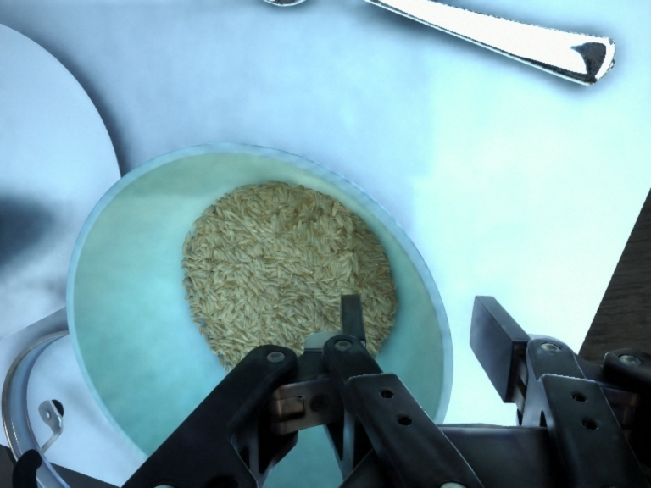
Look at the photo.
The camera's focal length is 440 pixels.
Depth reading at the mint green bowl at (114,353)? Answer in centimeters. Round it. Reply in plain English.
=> The depth at the mint green bowl at (114,353) is 19 centimeters.
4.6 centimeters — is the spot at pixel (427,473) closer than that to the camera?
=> no
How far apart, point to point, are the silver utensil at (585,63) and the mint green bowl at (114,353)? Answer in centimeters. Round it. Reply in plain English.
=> Measured point to point, the silver utensil at (585,63) and the mint green bowl at (114,353) are 23 centimeters apart.
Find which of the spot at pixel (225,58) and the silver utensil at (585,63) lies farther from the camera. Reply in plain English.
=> Between the spot at pixel (225,58) and the silver utensil at (585,63), the one lying at greater depth is the spot at pixel (225,58).
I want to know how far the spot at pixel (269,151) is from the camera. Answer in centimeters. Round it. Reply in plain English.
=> By my estimate, the spot at pixel (269,151) is 14 centimeters from the camera.
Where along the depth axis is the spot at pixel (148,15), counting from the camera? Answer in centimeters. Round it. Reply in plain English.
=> The image puts the spot at pixel (148,15) at a depth of 21 centimeters.
